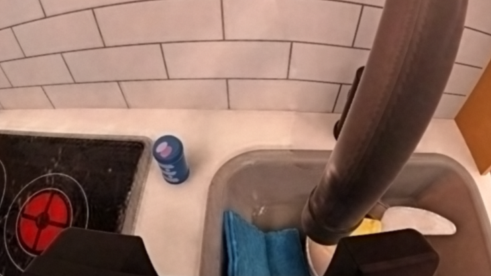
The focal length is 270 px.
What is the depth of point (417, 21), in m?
0.045
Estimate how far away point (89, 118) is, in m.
0.248
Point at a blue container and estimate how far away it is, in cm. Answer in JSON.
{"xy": [173, 151], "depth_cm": 17.6}
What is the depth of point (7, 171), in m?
0.198
